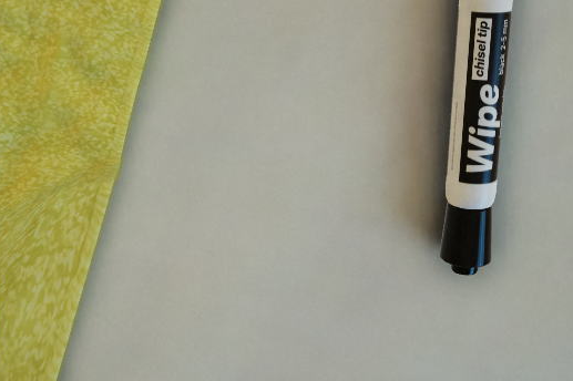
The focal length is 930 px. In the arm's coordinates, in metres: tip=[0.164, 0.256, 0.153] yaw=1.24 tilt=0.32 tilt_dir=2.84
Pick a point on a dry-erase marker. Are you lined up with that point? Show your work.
Dry-erase marker: at (485, 69)
Where the gripper would land: (279, 2)
Error right in the picture ≈ 0.073 m
Error up in the picture ≈ -0.021 m
Picture right, in the arm's axes = (cos(yaw), sin(yaw)) = (cos(1.24), sin(1.24)) = (0.325, 0.946)
Picture up, in the arm's axes = (-sin(yaw), cos(yaw)) = (-0.946, 0.325)
Move = error right × picture right + error up × picture up = 0.073 × (0.325, 0.946) + (-0.021) × (-0.946, 0.325) = (0.044, 0.062) m
New position = tip + move = (0.164, 0.256) + (0.044, 0.062) = (0.208, 0.318) m
Distance to move = √(0.044² + 0.062²) = 0.076 m
Lined up (within 0.02 m)? 0.076 ≥ 0.02, so no
